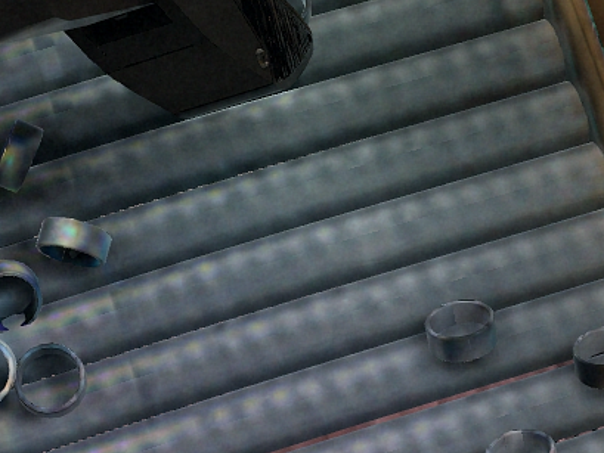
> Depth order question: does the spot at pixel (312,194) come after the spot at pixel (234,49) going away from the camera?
yep
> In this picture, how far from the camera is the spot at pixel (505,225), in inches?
21.6 inches
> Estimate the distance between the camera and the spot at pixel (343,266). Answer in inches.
21.4 inches
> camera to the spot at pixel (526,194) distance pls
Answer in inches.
21.5 inches
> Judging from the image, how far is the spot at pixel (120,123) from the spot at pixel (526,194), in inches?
4.2 inches
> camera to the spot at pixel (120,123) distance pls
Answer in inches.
21.8 inches
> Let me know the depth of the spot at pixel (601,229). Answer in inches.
21.4 inches
